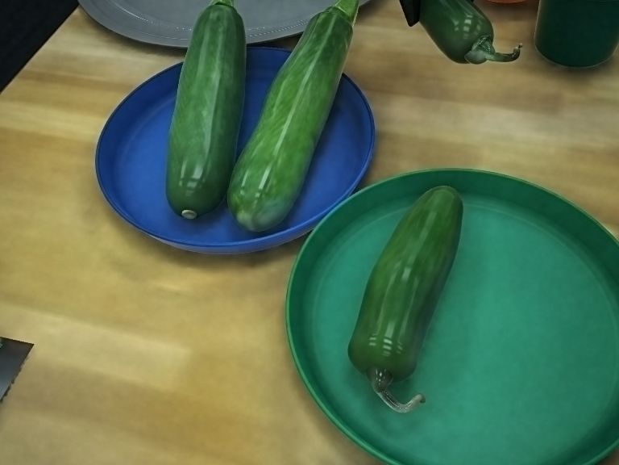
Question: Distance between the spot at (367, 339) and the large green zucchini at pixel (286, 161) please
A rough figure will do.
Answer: Approx. 12 centimetres

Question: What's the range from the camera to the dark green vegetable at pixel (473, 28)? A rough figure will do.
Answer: Approx. 32 centimetres

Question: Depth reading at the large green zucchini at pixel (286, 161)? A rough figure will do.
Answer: Approx. 35 centimetres

